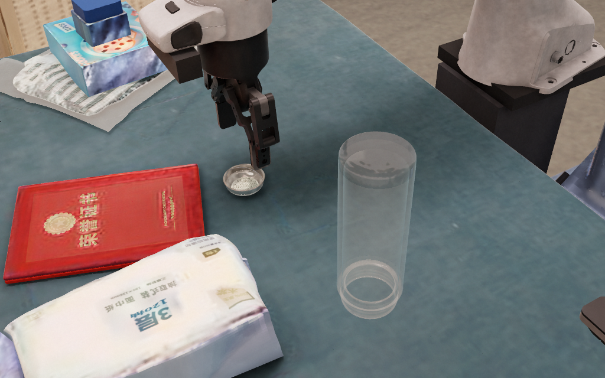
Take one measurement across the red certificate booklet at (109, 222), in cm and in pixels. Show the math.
Real size ≈ 22.0 cm
Edge pixels: (10, 235), (202, 210)
Apparent size = √((202 − 10)² + (235 − 210)²) = 194 px
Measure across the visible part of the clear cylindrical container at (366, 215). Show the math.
Real size ≈ 6.5 cm
Edge pixels: (337, 225), (409, 226)
Apparent size = √((409 − 337)² + (226 − 225)²) = 72 px
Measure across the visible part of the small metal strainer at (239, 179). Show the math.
Real size ≈ 5.0 cm
Edge pixels: (223, 179), (264, 179)
Apparent size = 264 − 223 = 41 px
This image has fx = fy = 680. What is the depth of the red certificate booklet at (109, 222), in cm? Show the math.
Distance from the camera = focal length × real size / apparent size = 680 × 22.0 / 194 = 77.1 cm
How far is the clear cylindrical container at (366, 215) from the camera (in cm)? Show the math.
Distance from the camera = focal length × real size / apparent size = 680 × 6.5 / 72 = 61.4 cm
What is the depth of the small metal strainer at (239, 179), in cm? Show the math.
Distance from the camera = focal length × real size / apparent size = 680 × 5.0 / 41 = 82.9 cm
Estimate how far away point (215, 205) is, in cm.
81.5
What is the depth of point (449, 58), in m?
1.031
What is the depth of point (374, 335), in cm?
66.8
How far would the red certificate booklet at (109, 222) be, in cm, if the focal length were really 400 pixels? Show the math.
Distance from the camera = focal length × real size / apparent size = 400 × 22.0 / 194 = 45.4 cm
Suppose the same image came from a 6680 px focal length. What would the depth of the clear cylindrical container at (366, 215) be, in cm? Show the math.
Distance from the camera = focal length × real size / apparent size = 6680 × 6.5 / 72 = 603.1 cm
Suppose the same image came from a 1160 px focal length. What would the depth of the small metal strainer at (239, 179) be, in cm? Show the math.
Distance from the camera = focal length × real size / apparent size = 1160 × 5.0 / 41 = 141.5 cm
